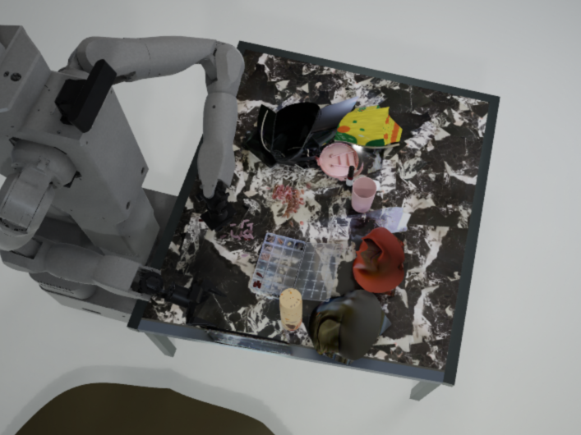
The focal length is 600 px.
Next, the distance between the black bag at pixel [320, 124] and the rust-red container at pixel [375, 276].
1.9ft
Straight-line distance, the pink round case at pixel [342, 157] to the olive-grey pouch at pixel [357, 327]?
2.1ft
Give me the range from the camera to the cream speckled cylinder at pixel [288, 298].
5.6ft
I'd like the distance from the camera to the pink cup at pixel [368, 192].
6.8ft
Let me know the depth of the olive-grey pouch at pixel [357, 327].
6.1ft
Does pixel [4, 204] appear closer to the camera than the pink round case at pixel [342, 157] in this picture?
yes
